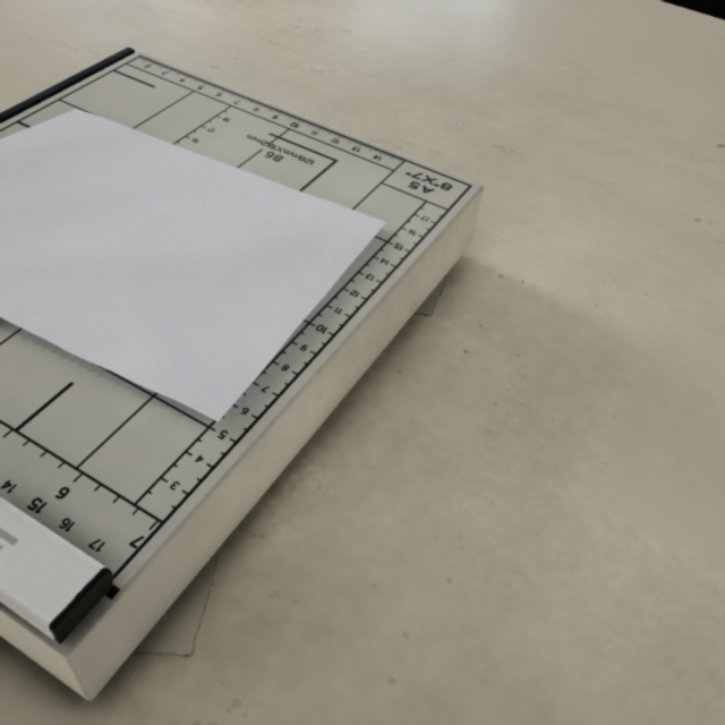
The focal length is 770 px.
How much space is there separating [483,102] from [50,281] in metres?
0.268

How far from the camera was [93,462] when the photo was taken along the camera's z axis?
203mm

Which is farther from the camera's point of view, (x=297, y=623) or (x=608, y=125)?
(x=608, y=125)

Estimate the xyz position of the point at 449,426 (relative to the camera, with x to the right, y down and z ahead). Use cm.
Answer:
(3.0, 2.2, 26.4)

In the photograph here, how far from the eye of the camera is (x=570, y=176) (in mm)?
377

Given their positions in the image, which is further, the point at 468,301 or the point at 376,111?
the point at 376,111

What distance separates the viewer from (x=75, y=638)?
6.75 inches

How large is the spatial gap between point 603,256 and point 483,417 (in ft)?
0.371

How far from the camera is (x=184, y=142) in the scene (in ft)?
1.008

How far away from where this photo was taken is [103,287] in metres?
0.243

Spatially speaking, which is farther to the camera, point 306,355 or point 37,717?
point 306,355

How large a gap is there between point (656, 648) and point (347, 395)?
0.124 metres

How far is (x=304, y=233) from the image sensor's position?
0.881 ft

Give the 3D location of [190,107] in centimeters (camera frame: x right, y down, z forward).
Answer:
(-7.3, -10.8, 32.5)

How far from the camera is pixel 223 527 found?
216 mm

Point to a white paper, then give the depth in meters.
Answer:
(134,253), 0.256 meters

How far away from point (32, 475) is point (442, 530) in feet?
0.388

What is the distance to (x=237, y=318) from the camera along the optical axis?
0.239 meters
